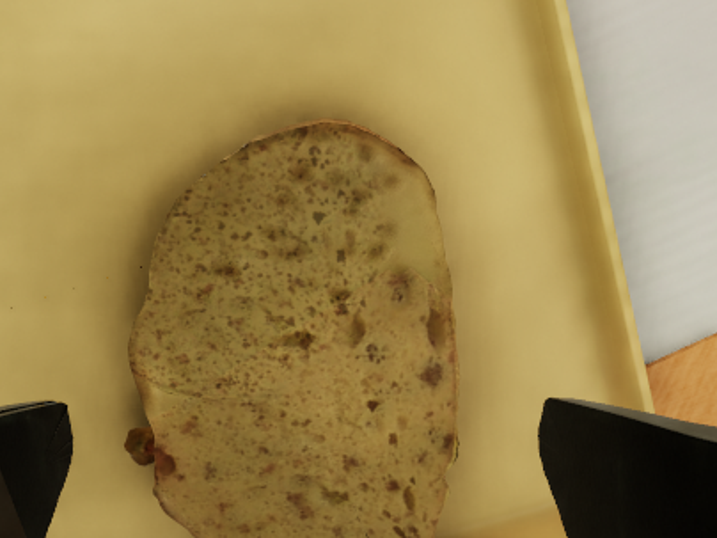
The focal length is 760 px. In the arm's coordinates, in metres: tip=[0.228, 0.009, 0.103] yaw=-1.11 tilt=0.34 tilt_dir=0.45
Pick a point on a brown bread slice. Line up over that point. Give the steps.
Brown bread slice: at (343, 269)
Spot straight below the gripper: (309, 311)
Gap right in the image ~ 0.008 m
Gap up in the image ~ 0.011 m
Image right, in the arm's axes = (cos(yaw), sin(yaw)) = (cos(-1.11), sin(-1.11)) = (0.445, -0.896)
Image up, in the arm's axes = (-sin(yaw), cos(yaw)) = (0.896, 0.445)
Move = gap right * image right + gap up * image up = 0.008 * (0.445, -0.896) + 0.011 * (0.896, 0.445) = (0.013, -0.002) m
New position = tip + move = (0.228, 0.009) + (0.013, -0.002) = (0.241, 0.007) m
Distance to move = sqrt(0.013**2 + (-0.002)**2) = 0.013 m
Lined up already (within 0.02 m)? 0.013 < 0.02, so yes
